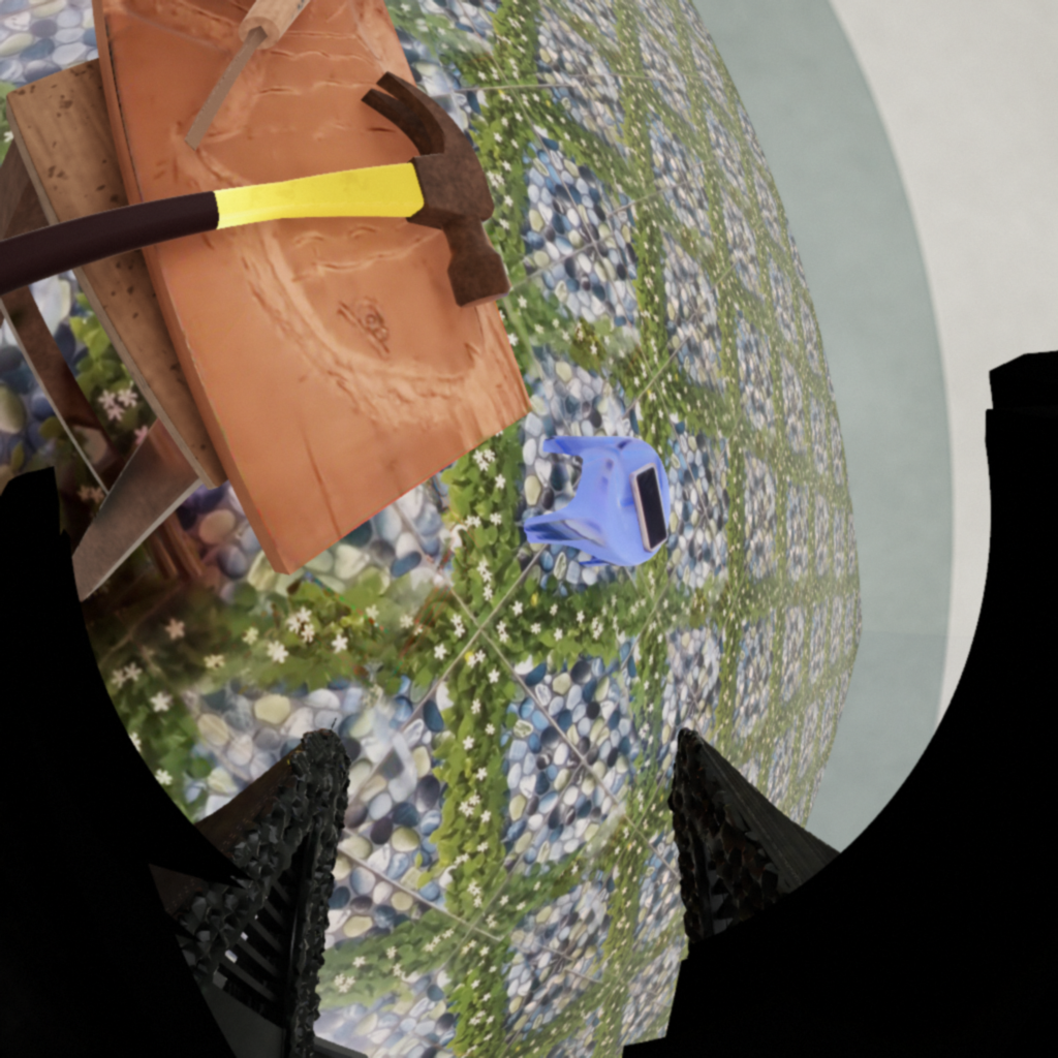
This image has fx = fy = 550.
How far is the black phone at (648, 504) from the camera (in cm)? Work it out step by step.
True size ≈ 14.3 cm
Edge pixels: (641, 467), (657, 548)
Apparent size = √((657 - 641)² + (548 - 467)²) = 83 px
Depth = focal length × true size / apparent size = 550 × 14.3 / 83 = 94.8 cm
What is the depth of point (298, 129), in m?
0.195
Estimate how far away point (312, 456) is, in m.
0.216
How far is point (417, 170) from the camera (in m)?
0.220
